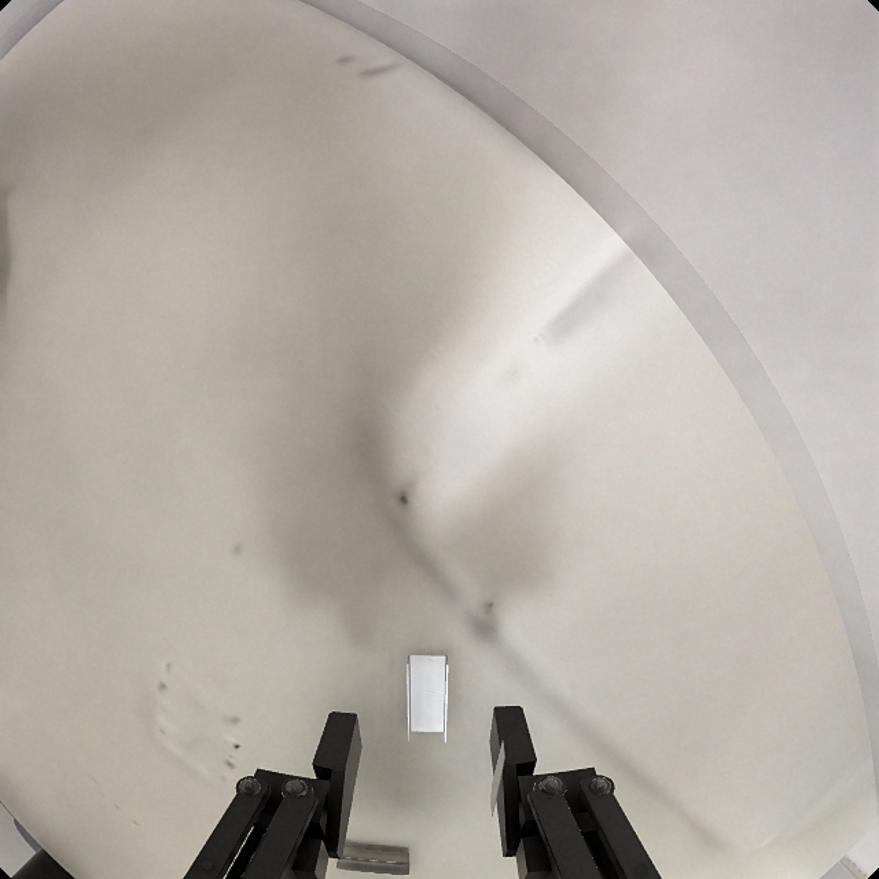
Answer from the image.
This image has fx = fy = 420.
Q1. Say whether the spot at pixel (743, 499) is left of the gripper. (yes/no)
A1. No.

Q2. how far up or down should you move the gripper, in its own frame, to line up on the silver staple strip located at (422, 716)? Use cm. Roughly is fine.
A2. It's 2 centimeters down.

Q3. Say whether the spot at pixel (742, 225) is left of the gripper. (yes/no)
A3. No.

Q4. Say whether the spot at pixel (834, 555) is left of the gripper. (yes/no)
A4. No.

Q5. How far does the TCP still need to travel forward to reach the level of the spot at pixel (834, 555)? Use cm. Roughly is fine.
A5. Estimated 3 centimeters.

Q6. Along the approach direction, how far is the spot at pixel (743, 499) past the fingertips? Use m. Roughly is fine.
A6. I'd say 0.04 meters.

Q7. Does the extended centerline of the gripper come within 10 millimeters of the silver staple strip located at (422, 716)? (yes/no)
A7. No.

